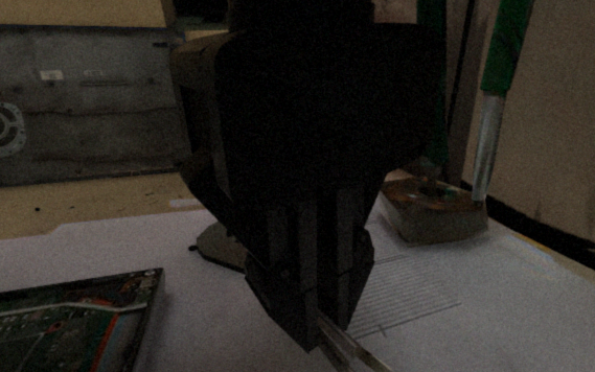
depth reading for the surface at <421, 116>	10.4 cm.
more distant of the surface at <126, 52> / the surface at <175, 14>	The surface at <126, 52>.
sensor-to-surface at <235, 207> distance	9.9 cm.
the surface at <211, 251> depth	25.6 cm.
camera range to the surface at <89, 362>	14.6 cm.
the surface at <306, 105> z distance from camera	7.9 cm.
